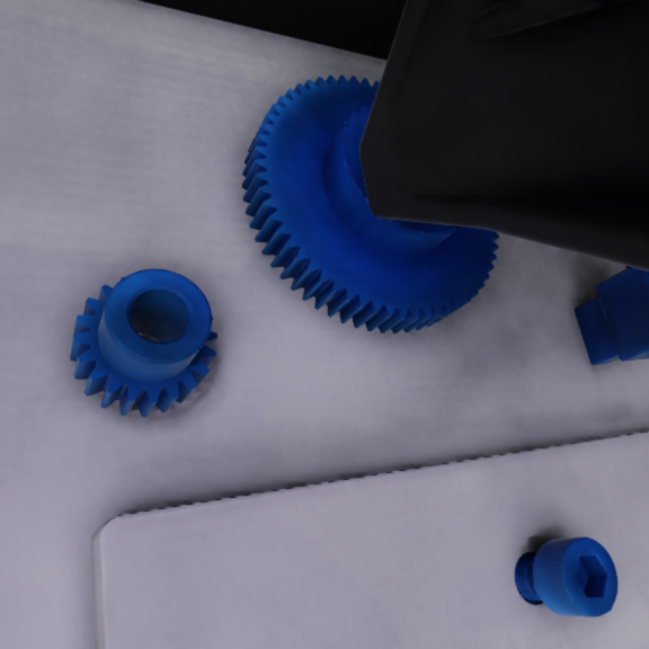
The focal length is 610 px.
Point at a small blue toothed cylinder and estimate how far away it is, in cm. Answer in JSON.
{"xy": [98, 331], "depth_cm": 9.7}
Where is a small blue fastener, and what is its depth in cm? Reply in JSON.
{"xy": [588, 576], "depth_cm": 11.0}
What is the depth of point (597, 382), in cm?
16.4
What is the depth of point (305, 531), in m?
0.099
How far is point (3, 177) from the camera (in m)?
0.109
